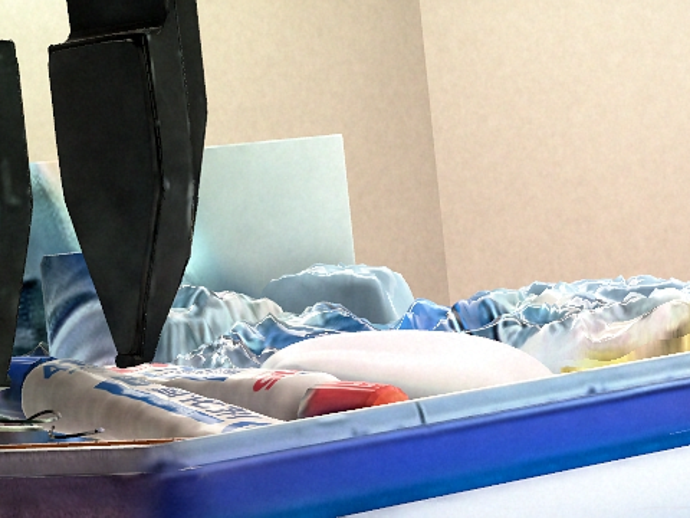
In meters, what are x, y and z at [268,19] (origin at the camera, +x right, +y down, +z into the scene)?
(-0.023, -0.070, 1.009)

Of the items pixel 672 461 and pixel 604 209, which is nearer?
pixel 672 461

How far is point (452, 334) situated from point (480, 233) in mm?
480

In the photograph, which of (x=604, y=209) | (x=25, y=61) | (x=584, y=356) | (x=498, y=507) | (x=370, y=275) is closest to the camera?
(x=498, y=507)

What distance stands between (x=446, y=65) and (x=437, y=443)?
0.56m

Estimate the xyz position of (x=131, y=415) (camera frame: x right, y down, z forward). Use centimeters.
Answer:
(-3.2, 2.4, 52.3)

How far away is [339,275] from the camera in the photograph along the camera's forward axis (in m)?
0.64

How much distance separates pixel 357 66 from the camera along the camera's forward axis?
1.03 meters

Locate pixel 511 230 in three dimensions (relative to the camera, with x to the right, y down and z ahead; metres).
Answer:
(0.050, -0.008, 1.038)

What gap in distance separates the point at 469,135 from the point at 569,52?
0.158 ft

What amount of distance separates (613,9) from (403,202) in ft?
0.30

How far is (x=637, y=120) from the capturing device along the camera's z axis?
1.00 m

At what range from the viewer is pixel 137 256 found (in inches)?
21.26

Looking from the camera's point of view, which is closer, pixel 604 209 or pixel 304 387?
pixel 304 387

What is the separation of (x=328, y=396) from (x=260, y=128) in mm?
492

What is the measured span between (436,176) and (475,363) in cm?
50.9

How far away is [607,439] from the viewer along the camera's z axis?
20.85 inches

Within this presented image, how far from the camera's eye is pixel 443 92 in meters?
1.05

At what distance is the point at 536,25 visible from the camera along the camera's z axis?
102.3cm

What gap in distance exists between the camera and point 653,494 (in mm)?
476

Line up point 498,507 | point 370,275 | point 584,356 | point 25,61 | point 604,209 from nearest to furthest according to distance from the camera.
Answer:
1. point 498,507
2. point 584,356
3. point 370,275
4. point 25,61
5. point 604,209

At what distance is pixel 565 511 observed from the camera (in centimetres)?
46.5

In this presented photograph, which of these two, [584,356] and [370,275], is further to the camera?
[370,275]
